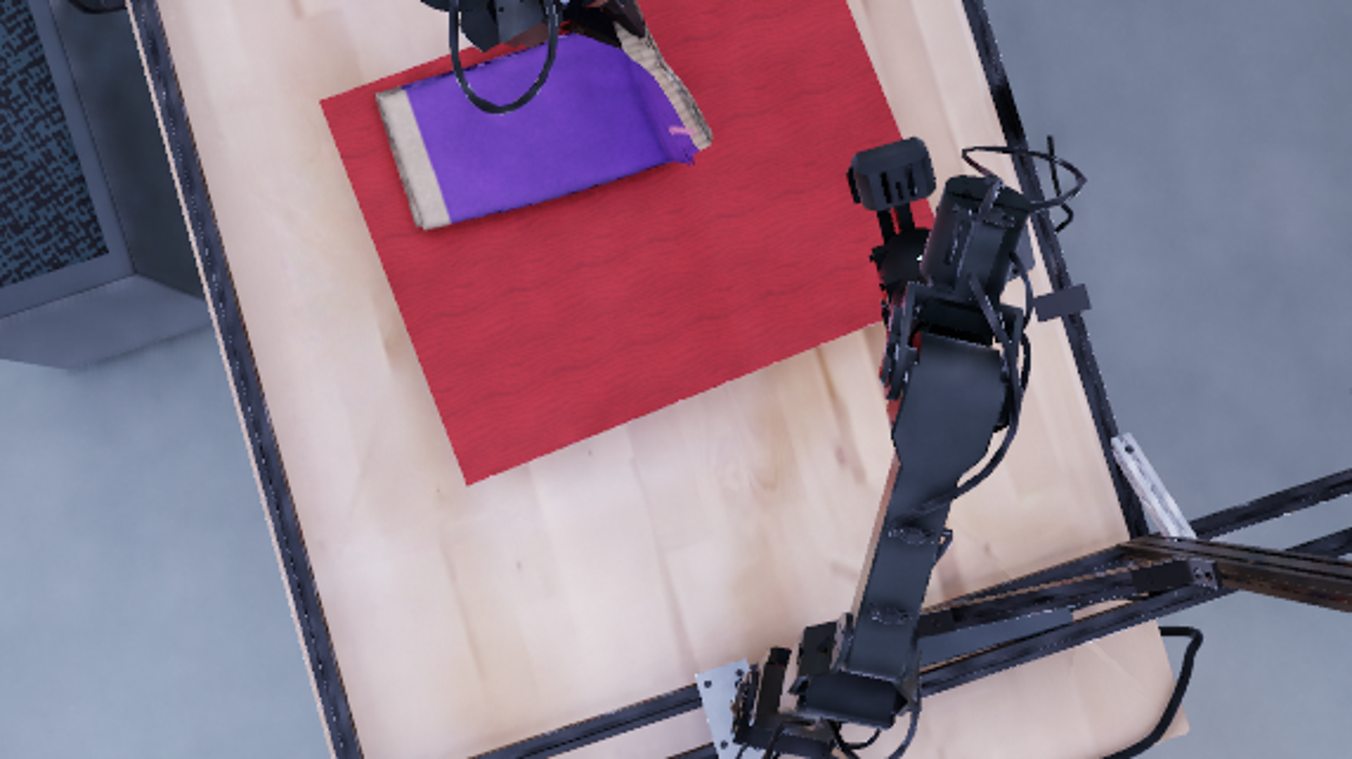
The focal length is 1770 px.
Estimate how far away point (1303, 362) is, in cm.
256.4
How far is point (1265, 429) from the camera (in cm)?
254.6
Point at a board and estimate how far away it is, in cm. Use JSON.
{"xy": [648, 261], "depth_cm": 156.3}
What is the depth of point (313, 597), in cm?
154.9
